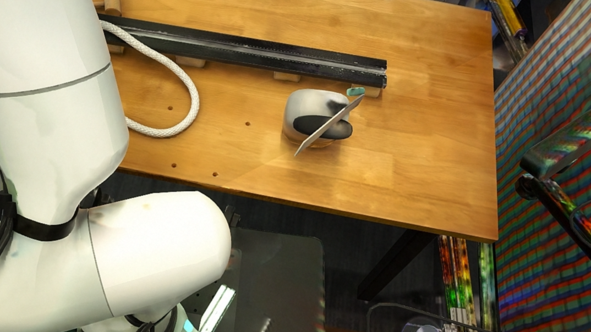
Of the long black beam @ <293, 64> and the rounded white headgear @ <328, 117>, the camera is closer to the rounded white headgear.
The white rope @ <195, 108> lies at roughly 111cm from the camera.
The camera is separated from pixel <209, 164> by 107cm.
